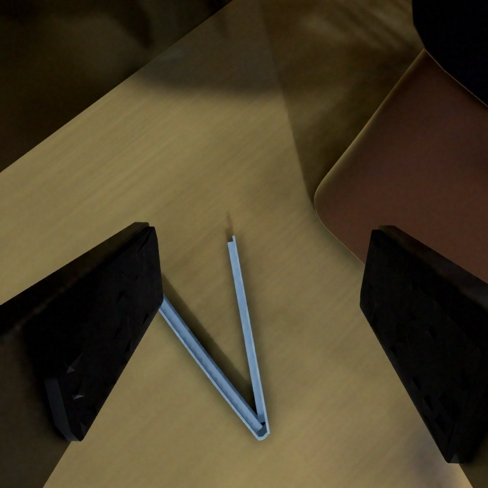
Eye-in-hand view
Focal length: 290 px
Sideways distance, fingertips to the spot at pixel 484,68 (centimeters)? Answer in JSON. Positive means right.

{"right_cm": 5.3}

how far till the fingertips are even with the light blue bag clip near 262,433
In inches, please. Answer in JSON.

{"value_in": 2.4}

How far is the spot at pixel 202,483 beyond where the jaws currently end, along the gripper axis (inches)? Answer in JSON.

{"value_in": 1.8}

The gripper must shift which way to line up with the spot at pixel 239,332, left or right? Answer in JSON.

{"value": "left"}

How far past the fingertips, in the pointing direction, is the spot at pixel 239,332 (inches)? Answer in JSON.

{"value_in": 4.0}

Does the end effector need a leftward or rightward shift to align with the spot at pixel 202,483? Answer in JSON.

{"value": "left"}

